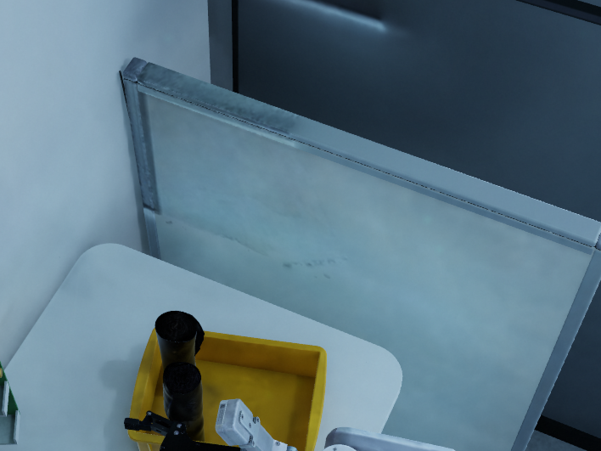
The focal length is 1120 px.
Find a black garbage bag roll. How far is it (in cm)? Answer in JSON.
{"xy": [188, 338], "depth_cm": 144.5}
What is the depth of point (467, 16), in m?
1.597
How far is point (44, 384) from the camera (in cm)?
160.2
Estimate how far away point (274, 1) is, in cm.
173.9
